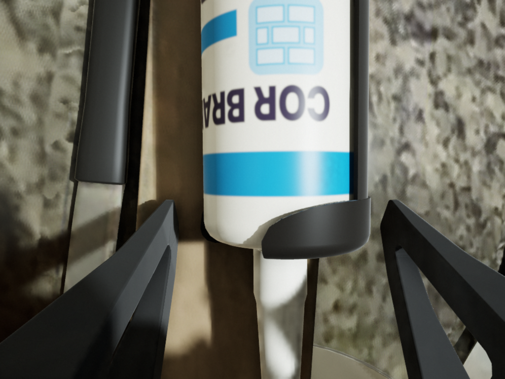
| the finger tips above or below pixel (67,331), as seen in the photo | Above. |
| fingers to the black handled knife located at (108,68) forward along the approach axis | 4.4 centimeters. |
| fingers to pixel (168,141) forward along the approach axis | 2.1 centimeters. |
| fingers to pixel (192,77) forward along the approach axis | 3.8 centimeters. |
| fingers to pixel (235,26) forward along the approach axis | 1.0 centimeters. |
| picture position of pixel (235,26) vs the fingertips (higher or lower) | Higher. |
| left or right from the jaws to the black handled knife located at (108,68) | Left. |
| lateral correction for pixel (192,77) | Left. |
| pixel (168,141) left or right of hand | Left. |
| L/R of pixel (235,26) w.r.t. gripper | Left. |
